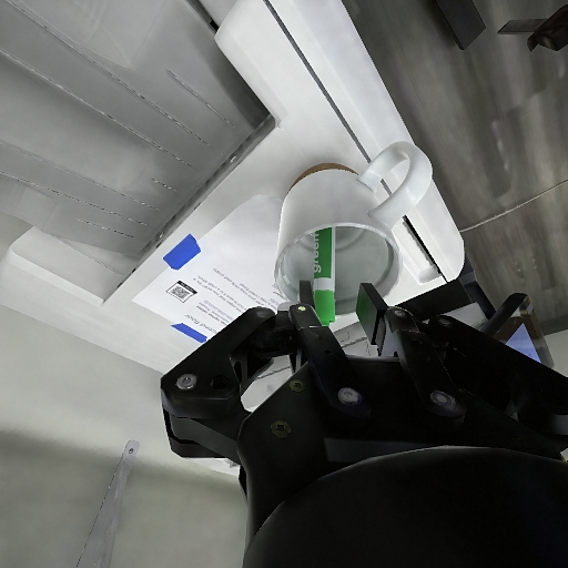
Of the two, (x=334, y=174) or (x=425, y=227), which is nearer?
(x=334, y=174)

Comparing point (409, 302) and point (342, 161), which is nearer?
point (342, 161)

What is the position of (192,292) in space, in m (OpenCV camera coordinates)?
(-0.129, 0.012, 0.375)

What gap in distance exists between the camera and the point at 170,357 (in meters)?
0.511

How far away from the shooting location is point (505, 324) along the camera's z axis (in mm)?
408

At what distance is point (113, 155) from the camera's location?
31.9cm

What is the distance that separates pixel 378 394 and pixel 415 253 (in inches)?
11.53

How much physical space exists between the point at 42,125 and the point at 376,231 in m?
0.350

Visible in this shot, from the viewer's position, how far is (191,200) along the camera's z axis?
440mm

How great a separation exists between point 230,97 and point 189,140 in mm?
68

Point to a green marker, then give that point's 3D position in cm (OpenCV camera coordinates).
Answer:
(322, 250), at (3.0, -2.7, 21.0)

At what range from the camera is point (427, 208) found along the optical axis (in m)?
0.281

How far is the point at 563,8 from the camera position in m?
0.309

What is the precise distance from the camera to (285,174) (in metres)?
0.252

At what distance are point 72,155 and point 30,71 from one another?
3.46 inches

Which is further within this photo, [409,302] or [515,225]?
[515,225]

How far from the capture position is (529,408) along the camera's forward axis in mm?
80

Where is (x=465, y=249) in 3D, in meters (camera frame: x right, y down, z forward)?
(1.024, -0.197, 1.506)
